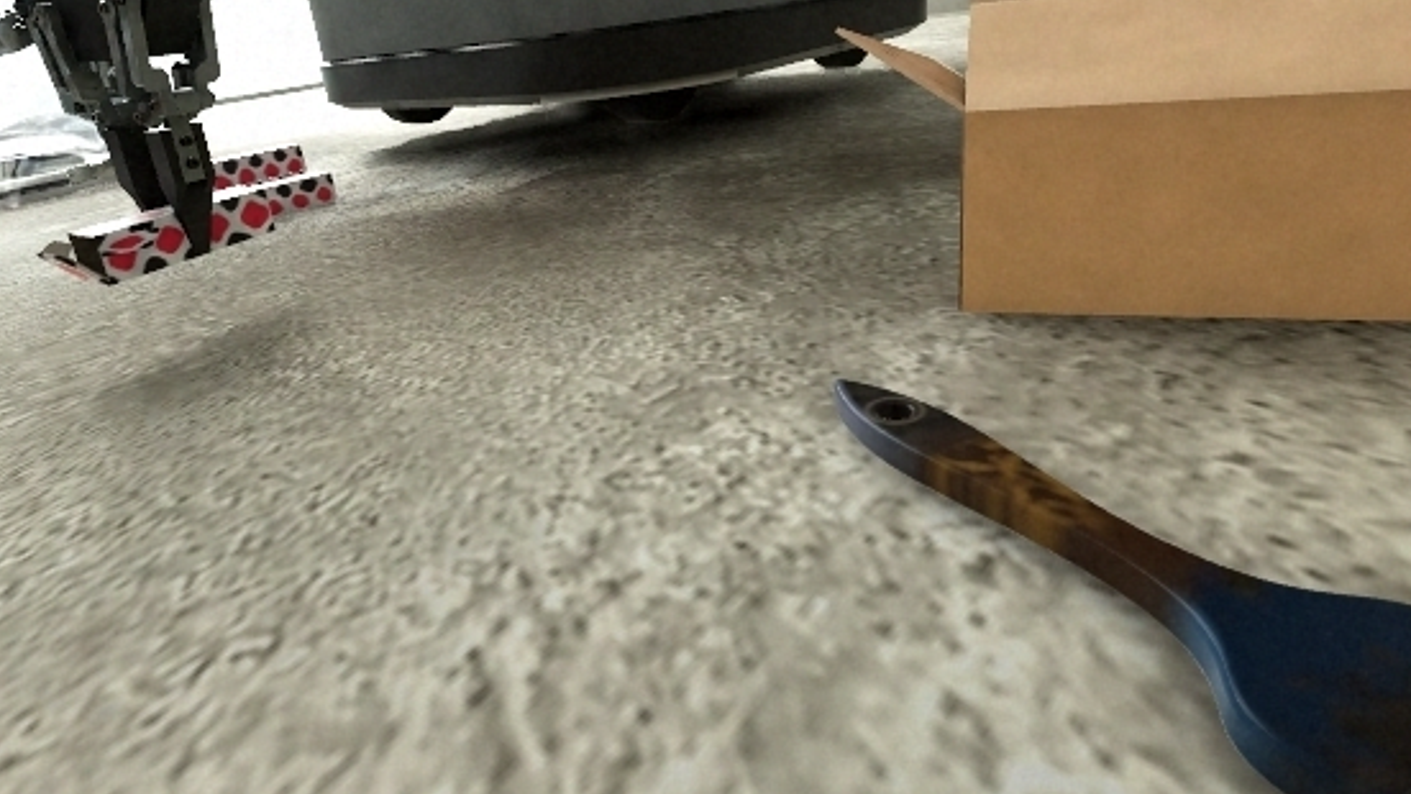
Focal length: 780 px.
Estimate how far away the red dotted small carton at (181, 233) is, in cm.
34.5
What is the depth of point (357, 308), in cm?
37.9
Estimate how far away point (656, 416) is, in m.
0.241
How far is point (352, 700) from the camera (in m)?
0.151
